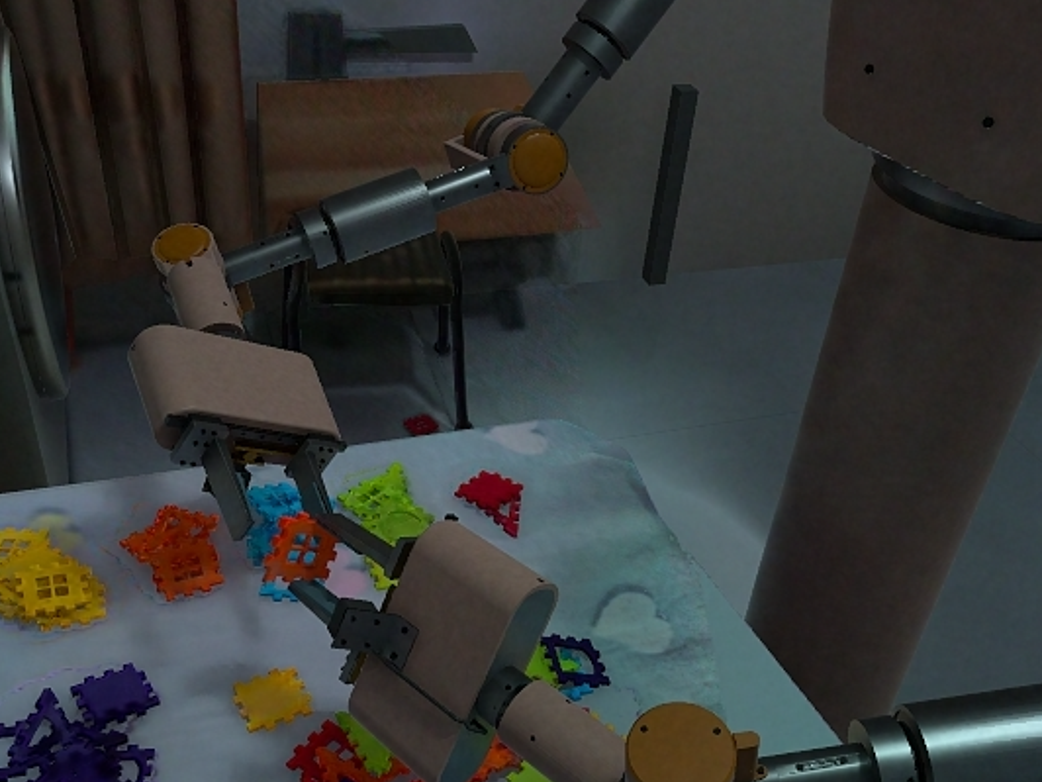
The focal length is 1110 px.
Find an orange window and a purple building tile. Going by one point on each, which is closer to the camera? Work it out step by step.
Orange window: at (190, 553), depth ≈ 91.6 cm
Purple building tile: at (100, 698), depth ≈ 79.8 cm
Compare the depths: 79.8 < 91.6
Closer: purple building tile
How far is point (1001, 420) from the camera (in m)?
0.927
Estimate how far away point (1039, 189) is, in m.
0.736
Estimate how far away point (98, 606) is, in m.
0.875
